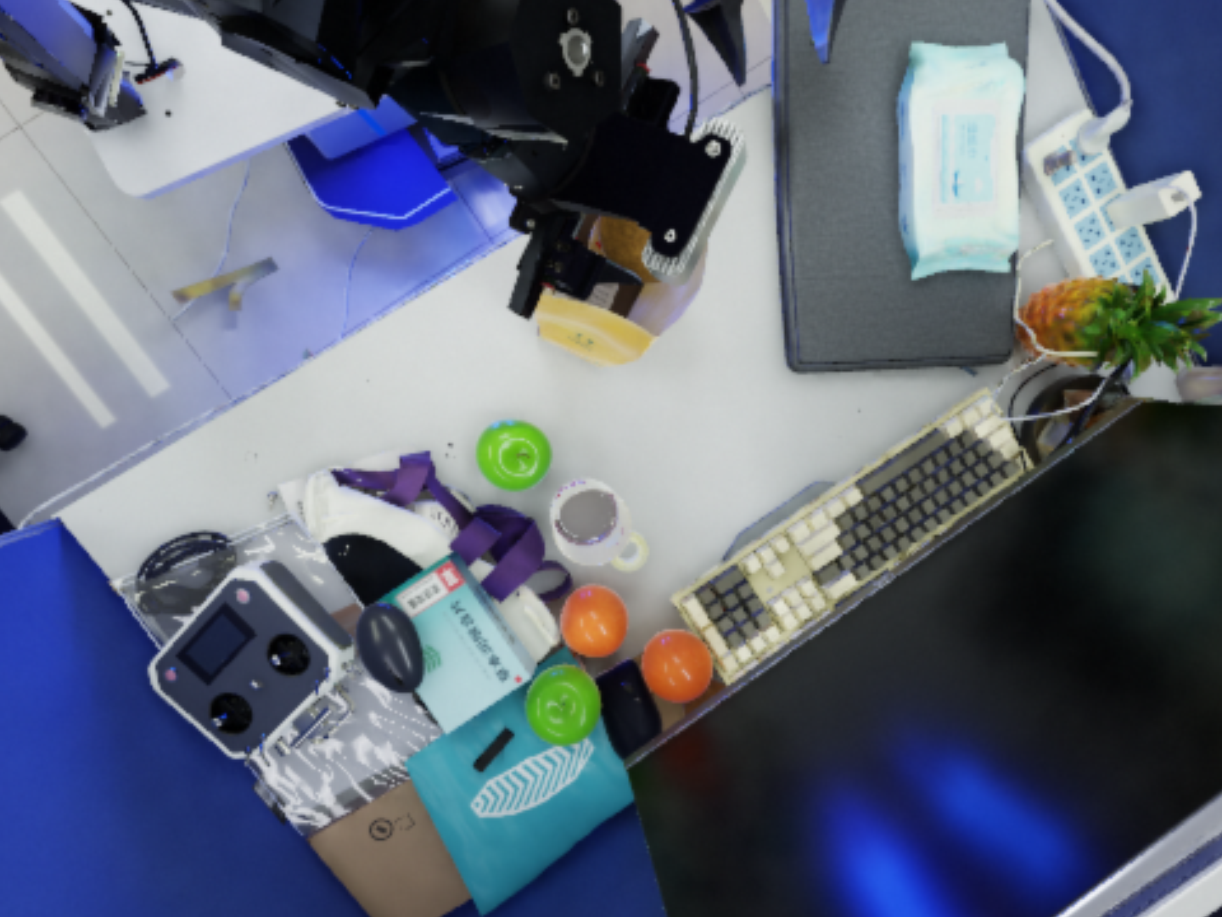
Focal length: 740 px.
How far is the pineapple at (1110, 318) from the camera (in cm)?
80.4
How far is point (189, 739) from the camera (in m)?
0.729
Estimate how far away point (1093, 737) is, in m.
0.427
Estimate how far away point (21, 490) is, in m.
1.408
